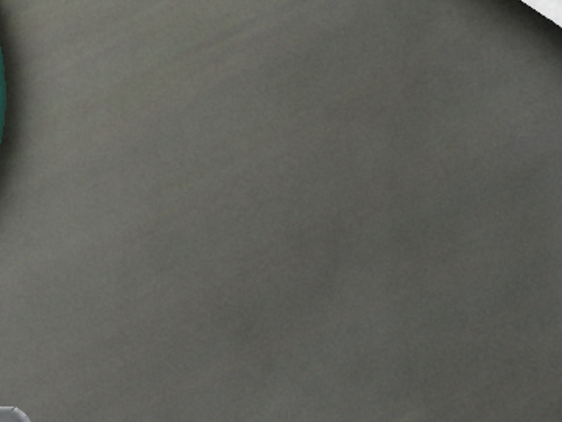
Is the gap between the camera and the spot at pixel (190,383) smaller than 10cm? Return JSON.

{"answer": false}

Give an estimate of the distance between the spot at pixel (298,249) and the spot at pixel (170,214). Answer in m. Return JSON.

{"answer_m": 0.025}

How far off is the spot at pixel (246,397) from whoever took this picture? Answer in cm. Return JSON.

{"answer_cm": 27.3}

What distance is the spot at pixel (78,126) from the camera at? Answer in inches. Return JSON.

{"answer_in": 10.8}

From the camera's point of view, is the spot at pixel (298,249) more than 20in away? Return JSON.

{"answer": false}

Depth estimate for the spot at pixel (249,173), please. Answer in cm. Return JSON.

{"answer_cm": 27.2}

